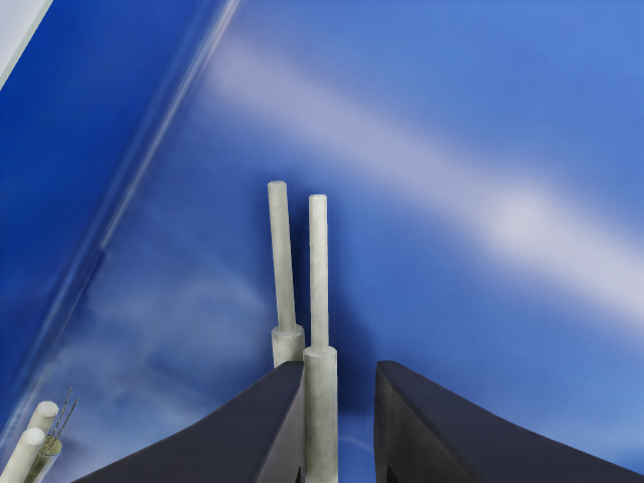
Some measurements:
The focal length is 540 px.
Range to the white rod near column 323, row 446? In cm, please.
Somewhere near 7.4 cm.

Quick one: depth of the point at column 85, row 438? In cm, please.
Looks like 8.5 cm.

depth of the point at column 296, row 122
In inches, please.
2.8 in or so.

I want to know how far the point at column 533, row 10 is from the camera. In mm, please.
66 mm from the camera.

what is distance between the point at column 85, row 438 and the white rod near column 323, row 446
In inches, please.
Estimated: 1.5 in.

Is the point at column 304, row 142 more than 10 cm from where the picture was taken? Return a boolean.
false

